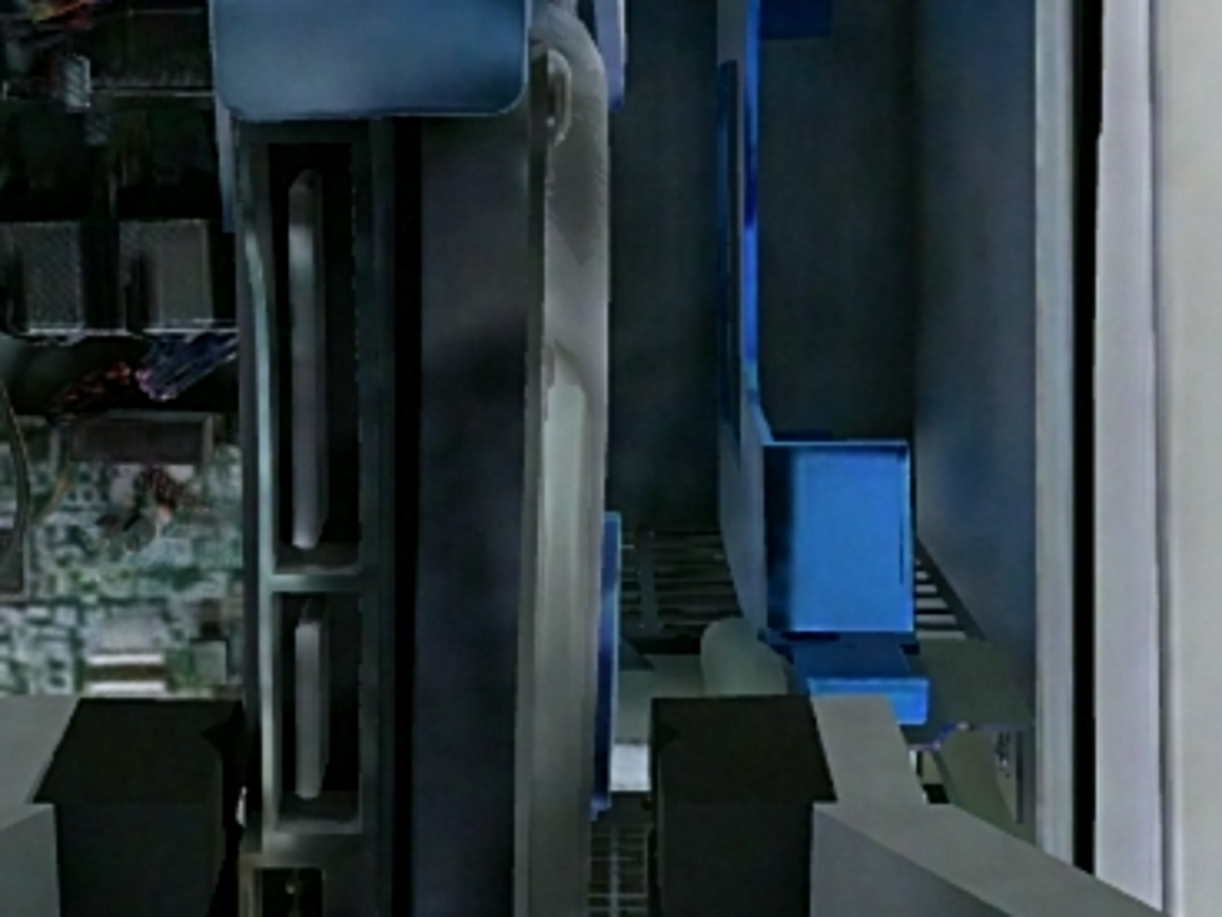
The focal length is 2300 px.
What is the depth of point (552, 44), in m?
0.15
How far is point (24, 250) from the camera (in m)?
0.37
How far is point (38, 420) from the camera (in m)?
0.45
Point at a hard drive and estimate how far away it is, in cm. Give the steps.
Location: (476, 579)
Edges: (239, 413), (607, 413)
Apparent size = 607 - 239 = 368 px
True size ≈ 2.1 cm
Depth = focal length * true size / apparent size = 2300 * 2.1 / 368 = 13.1 cm
